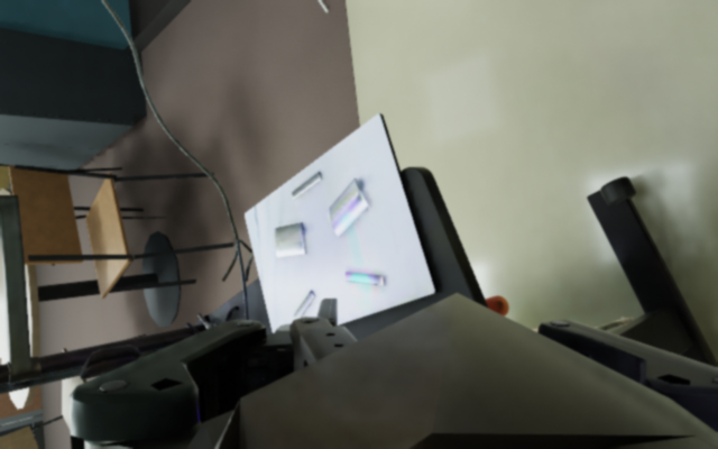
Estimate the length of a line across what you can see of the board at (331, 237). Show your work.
Physical size ≈ 19.3 cm
Endpoints: (309, 165), (357, 318)
Size in pixels = √((357 − 309)² + (318 − 165)²) = 160 px
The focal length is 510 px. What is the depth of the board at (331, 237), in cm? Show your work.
Distance = focal length × physical size ÷ size in pixels = 510 × 19.3 ÷ 160 = 61.5 cm
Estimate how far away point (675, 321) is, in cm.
95.4
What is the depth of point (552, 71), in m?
1.180
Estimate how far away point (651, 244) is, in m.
1.003
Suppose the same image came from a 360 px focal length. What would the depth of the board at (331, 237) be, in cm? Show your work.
Distance = focal length × physical size ÷ size in pixels = 360 × 19.3 ÷ 160 = 43.4 cm
